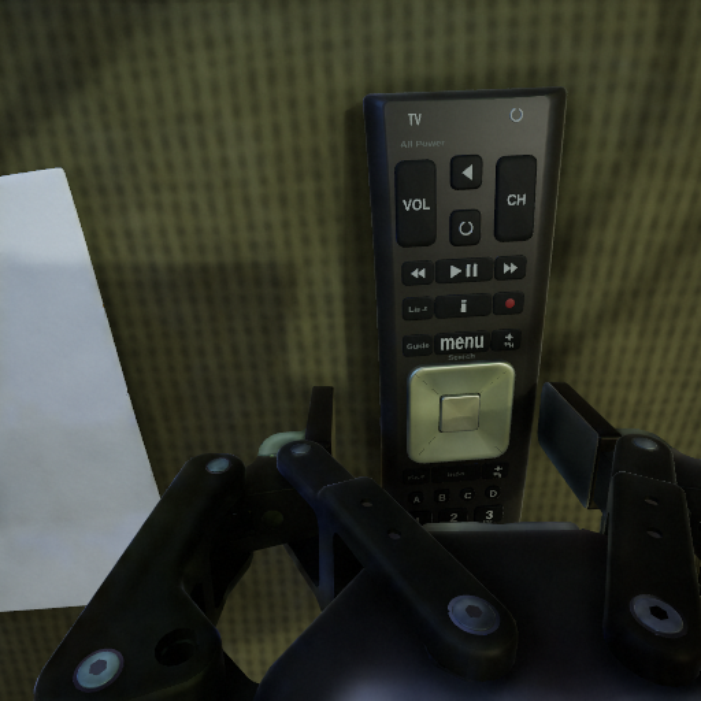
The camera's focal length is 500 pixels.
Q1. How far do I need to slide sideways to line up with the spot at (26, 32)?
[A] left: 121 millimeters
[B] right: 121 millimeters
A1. [A]

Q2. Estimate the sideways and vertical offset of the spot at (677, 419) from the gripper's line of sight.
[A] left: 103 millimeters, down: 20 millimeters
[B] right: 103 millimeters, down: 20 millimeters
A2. [B]

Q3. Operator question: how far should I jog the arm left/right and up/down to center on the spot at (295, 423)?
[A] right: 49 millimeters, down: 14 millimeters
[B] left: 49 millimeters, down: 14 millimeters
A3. [B]

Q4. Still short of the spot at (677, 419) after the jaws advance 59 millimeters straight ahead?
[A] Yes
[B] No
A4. [B]

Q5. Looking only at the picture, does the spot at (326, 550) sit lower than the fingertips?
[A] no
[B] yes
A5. [B]

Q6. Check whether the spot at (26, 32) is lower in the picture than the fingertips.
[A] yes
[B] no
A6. [B]

